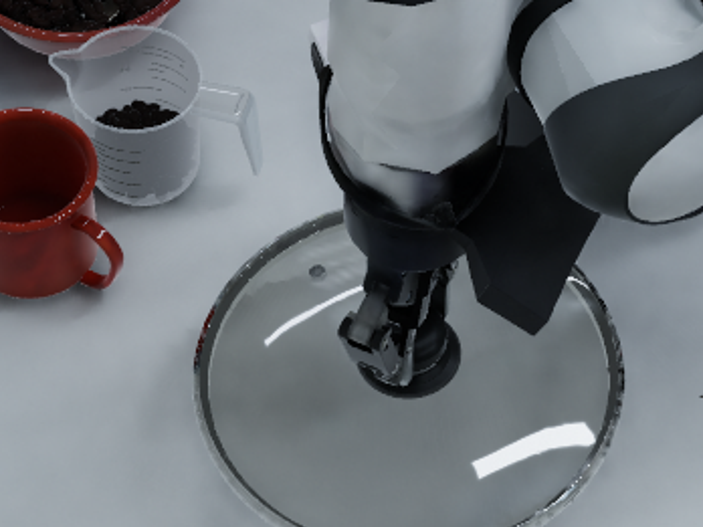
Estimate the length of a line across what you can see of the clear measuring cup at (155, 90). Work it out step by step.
Real size ~ 10.3 cm
Endpoints: (131, 26), (191, 183)
Size in the image = sqrt((191 - 131)**2 + (183 - 26)**2) = 168 px
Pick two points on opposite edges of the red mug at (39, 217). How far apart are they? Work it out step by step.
Real size ~ 11.3 cm
Endpoints: (24, 107), (50, 294)
Size in the image = sqrt((50 - 24)**2 + (294 - 107)**2) = 189 px
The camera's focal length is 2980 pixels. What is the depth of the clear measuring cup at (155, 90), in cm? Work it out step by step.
Depth = focal length * real size / size in the image = 2980 * 10.3 / 168 = 182.7 cm
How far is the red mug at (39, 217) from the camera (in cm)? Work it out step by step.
Depth = focal length * real size / size in the image = 2980 * 11.3 / 189 = 178.2 cm
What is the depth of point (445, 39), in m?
1.395
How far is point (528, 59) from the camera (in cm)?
143.4
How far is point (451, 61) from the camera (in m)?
1.407
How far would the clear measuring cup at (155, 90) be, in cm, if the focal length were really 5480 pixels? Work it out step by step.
Depth = focal length * real size / size in the image = 5480 * 10.3 / 168 = 336.0 cm
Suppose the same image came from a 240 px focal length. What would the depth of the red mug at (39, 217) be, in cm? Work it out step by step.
Depth = focal length * real size / size in the image = 240 * 11.3 / 189 = 14.3 cm
